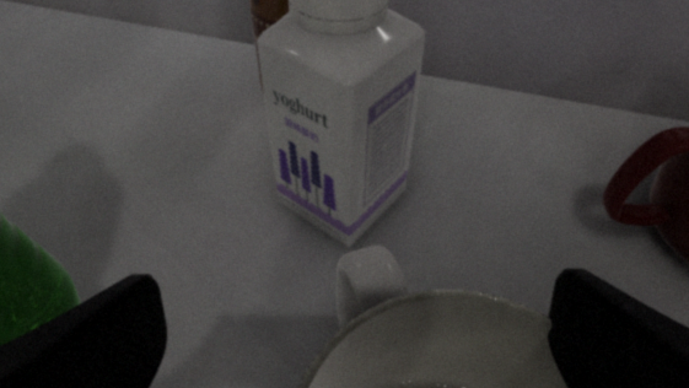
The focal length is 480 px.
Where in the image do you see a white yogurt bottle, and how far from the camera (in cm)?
(343, 27), 18.2 cm

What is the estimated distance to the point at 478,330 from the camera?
0.457 ft

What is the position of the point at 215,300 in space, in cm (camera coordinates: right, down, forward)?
(-6.0, 5.0, 22.7)

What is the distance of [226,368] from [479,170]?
0.180 meters

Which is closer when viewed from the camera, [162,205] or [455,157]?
[162,205]

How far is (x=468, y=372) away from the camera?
0.162 m

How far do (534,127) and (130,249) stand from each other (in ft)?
0.838

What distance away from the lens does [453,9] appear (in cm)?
32.7

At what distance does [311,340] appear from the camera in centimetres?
21.3

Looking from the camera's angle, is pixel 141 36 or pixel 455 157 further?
pixel 141 36

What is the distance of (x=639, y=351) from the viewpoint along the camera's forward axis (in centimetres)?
8.5

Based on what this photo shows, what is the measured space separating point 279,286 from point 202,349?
0.044 metres

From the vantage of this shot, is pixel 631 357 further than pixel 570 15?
No

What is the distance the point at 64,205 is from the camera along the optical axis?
26.9 cm

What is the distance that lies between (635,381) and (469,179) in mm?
202

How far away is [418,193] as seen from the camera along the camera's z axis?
0.276 metres

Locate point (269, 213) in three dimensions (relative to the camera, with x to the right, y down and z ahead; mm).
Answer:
(-40, 11, 265)

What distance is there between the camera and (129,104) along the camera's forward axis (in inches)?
13.09
